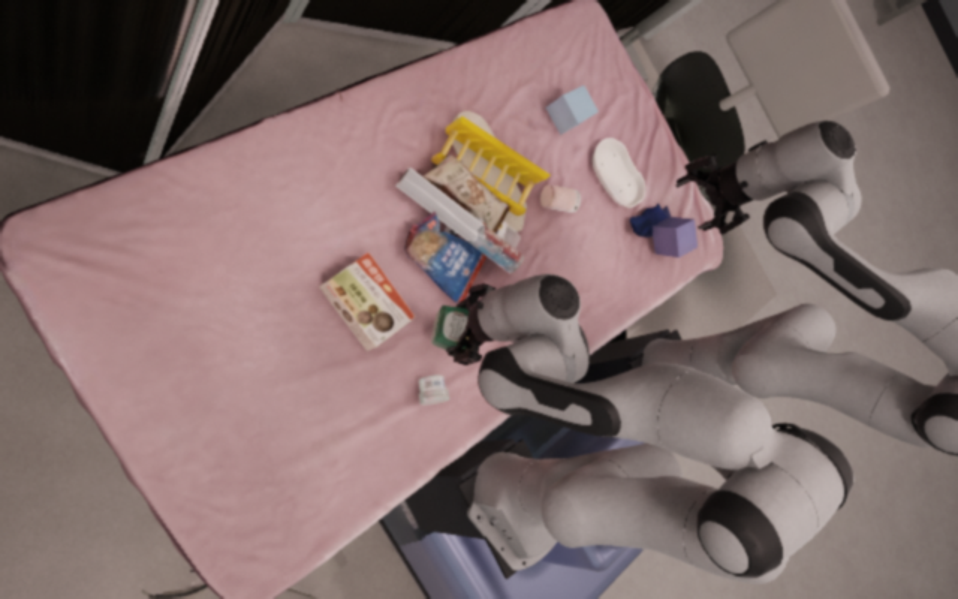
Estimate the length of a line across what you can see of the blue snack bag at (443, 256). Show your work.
Real span ≈ 10.2 cm
Edges: (427, 275), (459, 238)
Span in pixels = √((459 − 427)² + (275 − 238)²) = 49 px
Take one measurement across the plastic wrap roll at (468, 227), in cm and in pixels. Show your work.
Real span ≈ 29.0 cm
Edges: (402, 176), (519, 266)
Span in pixels = √((519 − 402)² + (266 − 176)²) = 148 px
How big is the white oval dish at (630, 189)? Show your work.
Real span ≈ 16.7 cm
Edges: (600, 142), (635, 204)
Span in pixels = √((635 − 600)² + (204 − 142)²) = 71 px
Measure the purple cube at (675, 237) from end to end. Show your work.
Real span ≈ 9.8 cm
Edges: (652, 237), (696, 237)
Span in pixels = 696 − 652 = 44 px
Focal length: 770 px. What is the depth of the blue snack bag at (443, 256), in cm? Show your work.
Depth = focal length × real span / span in pixels = 770 × 10.2 / 49 = 160.3 cm
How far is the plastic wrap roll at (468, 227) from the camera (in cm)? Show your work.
Depth = focal length × real span / span in pixels = 770 × 29.0 / 148 = 150.9 cm
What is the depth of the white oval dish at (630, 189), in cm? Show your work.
Depth = focal length × real span / span in pixels = 770 × 16.7 / 71 = 181.1 cm
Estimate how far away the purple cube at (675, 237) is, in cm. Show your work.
Depth = focal length × real span / span in pixels = 770 × 9.8 / 44 = 171.5 cm
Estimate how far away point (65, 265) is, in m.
1.20
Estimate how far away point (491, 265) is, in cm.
158.6
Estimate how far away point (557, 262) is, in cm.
167.1
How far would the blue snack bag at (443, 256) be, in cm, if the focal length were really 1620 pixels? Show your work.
Depth = focal length × real span / span in pixels = 1620 × 10.2 / 49 = 337.2 cm
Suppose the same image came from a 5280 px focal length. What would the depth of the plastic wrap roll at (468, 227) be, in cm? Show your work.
Depth = focal length × real span / span in pixels = 5280 × 29.0 / 148 = 1034.6 cm
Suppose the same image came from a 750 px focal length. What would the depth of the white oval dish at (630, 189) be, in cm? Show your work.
Depth = focal length × real span / span in pixels = 750 × 16.7 / 71 = 176.4 cm
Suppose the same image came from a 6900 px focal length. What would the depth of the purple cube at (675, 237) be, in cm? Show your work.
Depth = focal length × real span / span in pixels = 6900 × 9.8 / 44 = 1536.8 cm
